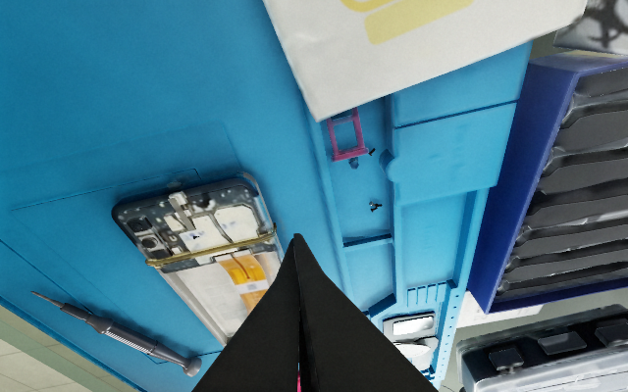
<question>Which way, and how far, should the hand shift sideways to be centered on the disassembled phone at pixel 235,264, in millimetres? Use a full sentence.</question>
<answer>Laterally, the disassembled phone at pixel 235,264 lies away from the gripper tips by 37mm to the left.</answer>
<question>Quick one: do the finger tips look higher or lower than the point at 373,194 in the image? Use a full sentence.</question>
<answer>The finger tips are lower in the image.</answer>
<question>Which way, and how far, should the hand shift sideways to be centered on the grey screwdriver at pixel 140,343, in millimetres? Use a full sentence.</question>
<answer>Laterally, the grey screwdriver at pixel 140,343 lies away from the gripper tips by 119mm to the left.</answer>
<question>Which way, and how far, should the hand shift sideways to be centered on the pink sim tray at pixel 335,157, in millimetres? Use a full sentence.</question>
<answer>Laterally, the pink sim tray at pixel 335,157 lies away from the gripper tips by 21mm to the right.</answer>
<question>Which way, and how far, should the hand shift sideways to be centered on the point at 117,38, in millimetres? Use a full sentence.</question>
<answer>Laterally, the point at 117,38 lies away from the gripper tips by 61mm to the left.</answer>
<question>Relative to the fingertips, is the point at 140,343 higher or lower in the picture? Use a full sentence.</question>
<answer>The point at 140,343 is lower in the picture.</answer>
